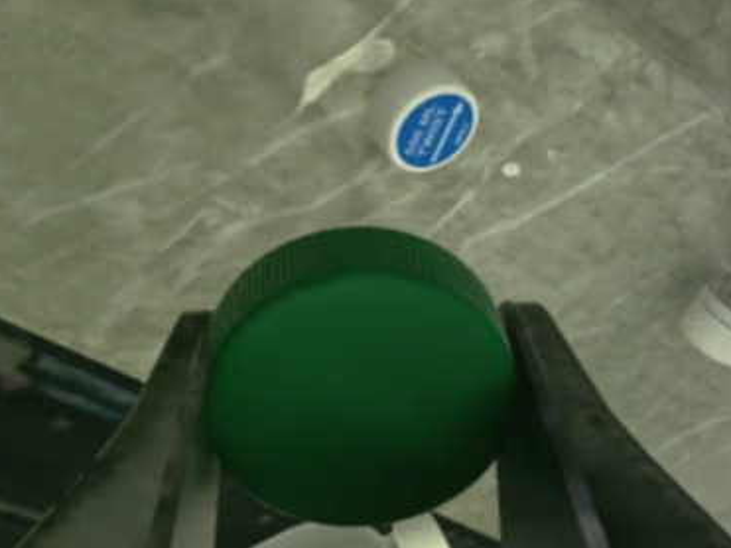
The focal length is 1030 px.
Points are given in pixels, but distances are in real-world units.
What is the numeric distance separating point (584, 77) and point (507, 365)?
231 mm

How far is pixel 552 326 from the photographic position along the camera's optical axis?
135 millimetres

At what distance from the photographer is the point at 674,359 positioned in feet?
1.593

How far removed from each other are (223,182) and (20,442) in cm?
11.3

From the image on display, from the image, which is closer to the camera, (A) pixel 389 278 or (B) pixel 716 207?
(A) pixel 389 278

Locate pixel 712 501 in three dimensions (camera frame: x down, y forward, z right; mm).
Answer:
(132, 614, 200)

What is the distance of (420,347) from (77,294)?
0.202 meters

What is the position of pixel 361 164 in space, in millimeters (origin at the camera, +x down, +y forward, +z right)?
(-34, 320, -1)

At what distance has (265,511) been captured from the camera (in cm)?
41.9

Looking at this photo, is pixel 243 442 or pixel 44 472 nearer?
pixel 243 442

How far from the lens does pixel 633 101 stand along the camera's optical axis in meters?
0.357

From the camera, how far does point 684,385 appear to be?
50.6cm

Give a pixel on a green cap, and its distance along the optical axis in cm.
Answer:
(347,395), 12.6 cm

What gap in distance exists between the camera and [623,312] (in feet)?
1.445

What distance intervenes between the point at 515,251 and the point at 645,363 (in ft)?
0.420

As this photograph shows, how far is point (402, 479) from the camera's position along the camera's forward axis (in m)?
0.134

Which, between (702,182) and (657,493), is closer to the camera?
(657,493)

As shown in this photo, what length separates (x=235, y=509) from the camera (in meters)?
0.410
